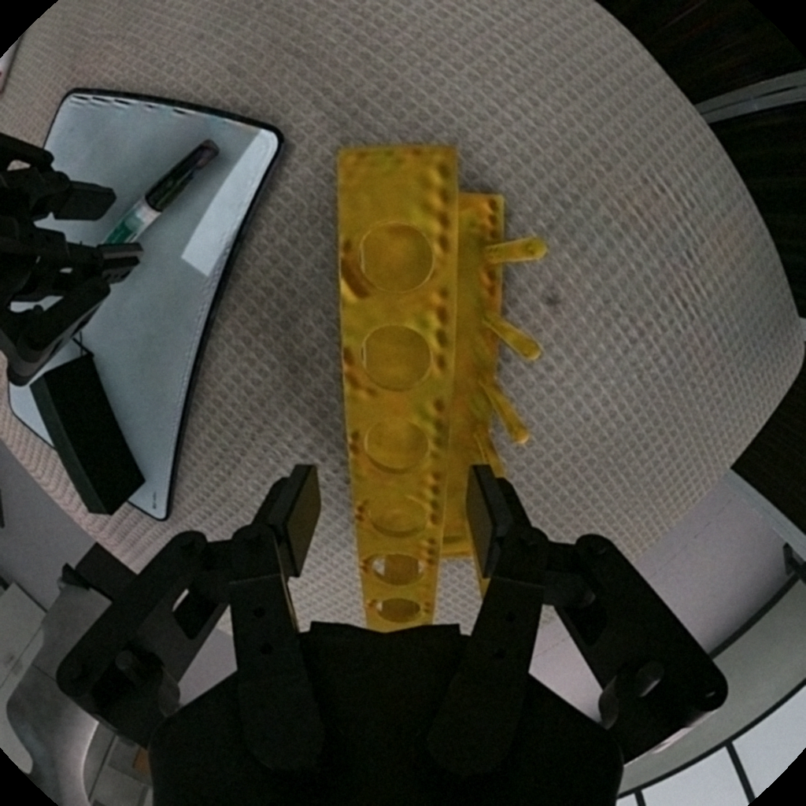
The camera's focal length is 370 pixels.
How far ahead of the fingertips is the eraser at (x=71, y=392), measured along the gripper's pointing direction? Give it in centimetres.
5.3 centimetres
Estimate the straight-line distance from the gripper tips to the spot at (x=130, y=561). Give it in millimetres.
343 millimetres
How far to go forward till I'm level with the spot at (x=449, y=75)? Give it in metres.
0.088 metres
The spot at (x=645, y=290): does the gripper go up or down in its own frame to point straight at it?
Up
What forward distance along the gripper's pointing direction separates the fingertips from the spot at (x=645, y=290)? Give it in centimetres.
8.9 centimetres
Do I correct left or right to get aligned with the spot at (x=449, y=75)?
Right
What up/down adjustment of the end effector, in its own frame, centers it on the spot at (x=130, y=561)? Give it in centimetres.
17.7 centimetres down
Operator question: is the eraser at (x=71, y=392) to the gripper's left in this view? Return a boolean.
True
